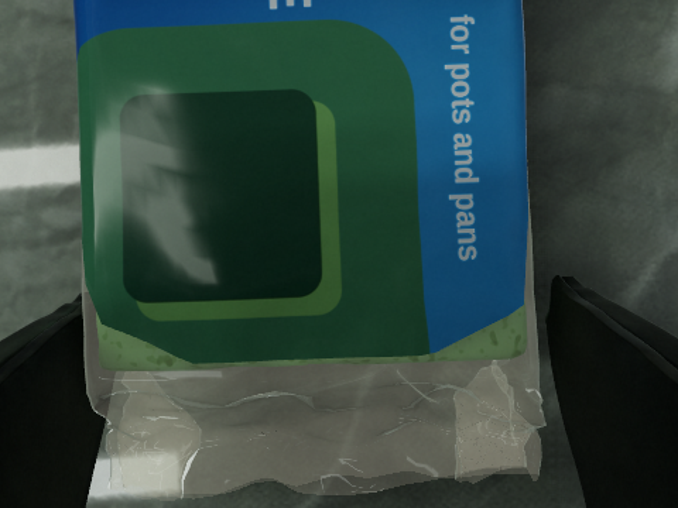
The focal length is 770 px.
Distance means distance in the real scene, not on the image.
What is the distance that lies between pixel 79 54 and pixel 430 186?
0.201 ft

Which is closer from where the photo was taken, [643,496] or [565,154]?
[643,496]

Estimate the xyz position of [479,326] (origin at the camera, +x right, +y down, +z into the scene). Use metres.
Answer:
(0.023, 0.012, 0.124)

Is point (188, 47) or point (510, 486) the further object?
point (510, 486)

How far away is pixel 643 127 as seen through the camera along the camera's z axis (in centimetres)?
18.1

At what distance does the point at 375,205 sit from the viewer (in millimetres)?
124

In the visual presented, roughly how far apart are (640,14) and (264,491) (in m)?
0.144

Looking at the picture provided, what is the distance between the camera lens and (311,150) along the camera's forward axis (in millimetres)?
125

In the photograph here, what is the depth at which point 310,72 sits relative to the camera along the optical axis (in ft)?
0.409

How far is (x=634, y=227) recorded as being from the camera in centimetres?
18.1

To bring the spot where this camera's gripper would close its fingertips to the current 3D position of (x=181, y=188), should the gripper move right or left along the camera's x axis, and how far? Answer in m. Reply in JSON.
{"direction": "left", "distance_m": 0.024}

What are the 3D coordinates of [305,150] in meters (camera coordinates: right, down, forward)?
(-0.005, -0.017, 0.125)

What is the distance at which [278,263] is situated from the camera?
4.89 inches

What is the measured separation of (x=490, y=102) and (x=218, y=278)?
0.173 feet

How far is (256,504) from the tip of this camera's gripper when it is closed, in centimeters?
7.0

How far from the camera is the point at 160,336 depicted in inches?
4.91

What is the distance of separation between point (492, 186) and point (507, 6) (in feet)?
0.097

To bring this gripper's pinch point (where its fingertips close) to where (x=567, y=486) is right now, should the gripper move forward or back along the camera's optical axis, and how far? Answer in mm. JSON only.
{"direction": "forward", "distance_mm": 39}

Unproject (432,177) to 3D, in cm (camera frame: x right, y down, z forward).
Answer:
(1.5, -1.3, 12.4)

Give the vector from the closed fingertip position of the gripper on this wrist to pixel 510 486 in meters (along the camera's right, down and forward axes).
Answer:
(0.042, 0.050, 0.039)

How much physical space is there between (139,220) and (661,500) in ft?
0.287

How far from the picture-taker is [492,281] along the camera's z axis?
12.4 centimetres

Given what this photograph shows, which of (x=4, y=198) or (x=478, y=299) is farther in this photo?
(x=4, y=198)

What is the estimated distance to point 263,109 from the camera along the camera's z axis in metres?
0.125

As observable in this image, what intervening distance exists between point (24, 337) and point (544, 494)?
0.405 feet
